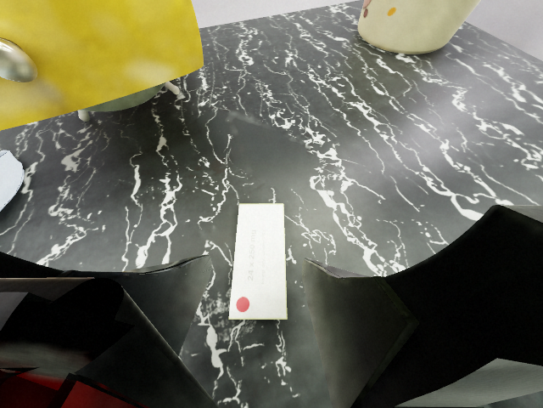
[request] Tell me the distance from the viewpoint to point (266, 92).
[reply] It's roughly 11.8 inches from the lens.
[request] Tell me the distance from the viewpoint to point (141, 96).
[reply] It's roughly 10.1 inches from the lens.
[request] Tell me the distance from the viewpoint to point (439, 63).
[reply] It's roughly 13.0 inches from the lens.
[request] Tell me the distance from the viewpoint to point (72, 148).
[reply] It's roughly 9.8 inches from the lens.
